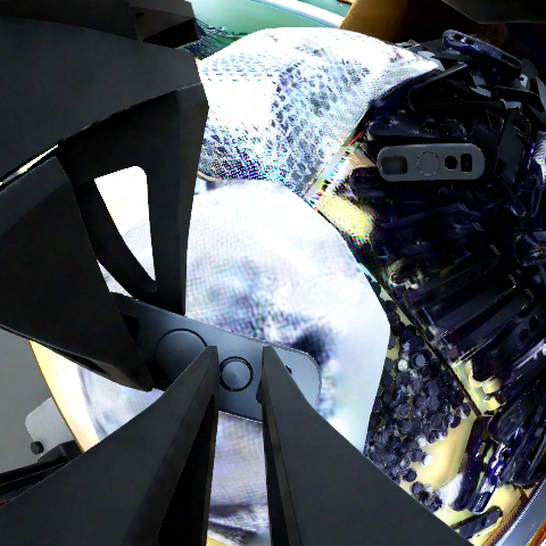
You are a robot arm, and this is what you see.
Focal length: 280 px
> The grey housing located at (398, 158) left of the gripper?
no
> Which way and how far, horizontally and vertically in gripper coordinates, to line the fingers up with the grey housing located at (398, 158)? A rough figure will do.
right by 12 centimeters, then up by 6 centimeters
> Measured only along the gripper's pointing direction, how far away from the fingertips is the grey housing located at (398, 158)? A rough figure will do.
15 centimeters
